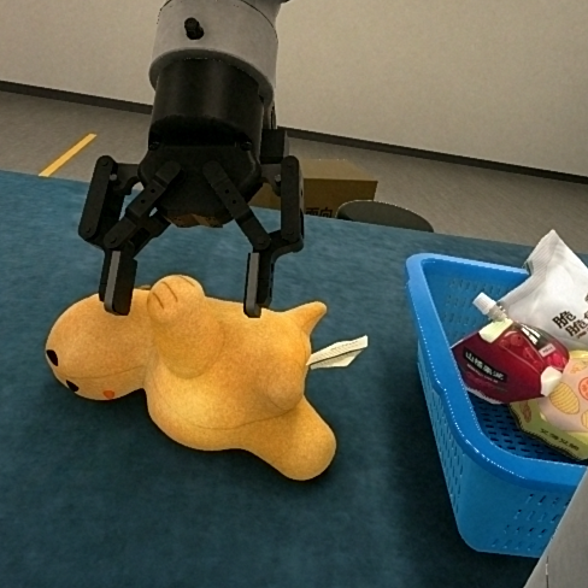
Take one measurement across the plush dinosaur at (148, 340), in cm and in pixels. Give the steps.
True size ≈ 17.5 cm
Edge pixels: (61, 314), (303, 389)
Size in the image = √((303 − 61)² + (389 − 314)²) = 253 px
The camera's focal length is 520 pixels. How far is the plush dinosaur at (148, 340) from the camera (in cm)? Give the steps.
Depth = focal length × true size ÷ size in the image = 520 × 17.5 ÷ 253 = 36.0 cm
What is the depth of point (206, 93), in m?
0.33
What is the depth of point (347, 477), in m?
0.37
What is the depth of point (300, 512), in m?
0.34
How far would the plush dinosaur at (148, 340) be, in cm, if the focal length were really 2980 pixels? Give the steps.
Depth = focal length × true size ÷ size in the image = 2980 × 17.5 ÷ 253 = 206.1 cm
